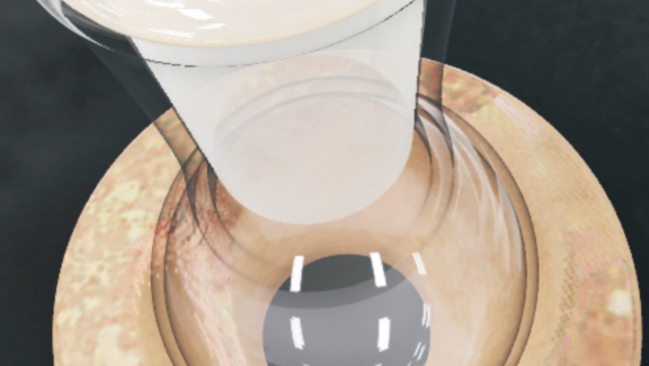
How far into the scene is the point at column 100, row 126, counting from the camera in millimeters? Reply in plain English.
I'd estimate 170 millimeters.
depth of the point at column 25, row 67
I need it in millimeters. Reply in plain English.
It's about 181 millimeters away.
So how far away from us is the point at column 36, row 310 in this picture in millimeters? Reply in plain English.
145 millimeters, roughly.
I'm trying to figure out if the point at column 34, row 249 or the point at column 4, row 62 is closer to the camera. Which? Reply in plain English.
The point at column 34, row 249 is the nearer one.
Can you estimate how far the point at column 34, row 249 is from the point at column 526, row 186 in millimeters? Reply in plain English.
Approximately 118 millimeters.
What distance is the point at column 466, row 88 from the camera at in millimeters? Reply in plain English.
Its depth is about 99 millimeters.
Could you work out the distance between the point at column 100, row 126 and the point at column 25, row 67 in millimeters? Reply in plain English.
That's roughly 32 millimeters.
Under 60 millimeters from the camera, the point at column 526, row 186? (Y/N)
N
